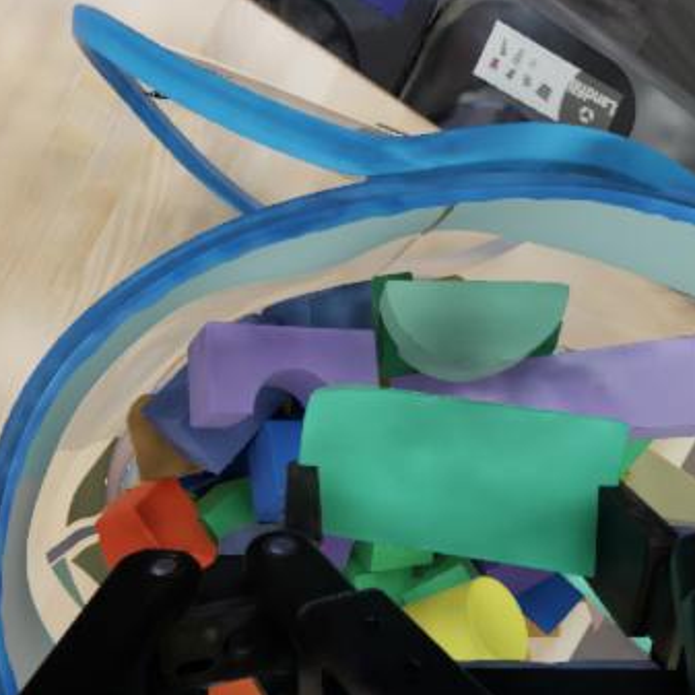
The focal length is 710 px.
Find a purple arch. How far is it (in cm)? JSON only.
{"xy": [229, 370], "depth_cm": 27.6}
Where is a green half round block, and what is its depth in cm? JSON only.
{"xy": [448, 318], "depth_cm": 29.1}
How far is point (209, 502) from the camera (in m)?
0.369
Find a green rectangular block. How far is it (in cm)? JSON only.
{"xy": [403, 498], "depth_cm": 15.1}
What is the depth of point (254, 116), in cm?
19.9
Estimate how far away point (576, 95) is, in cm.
94.6
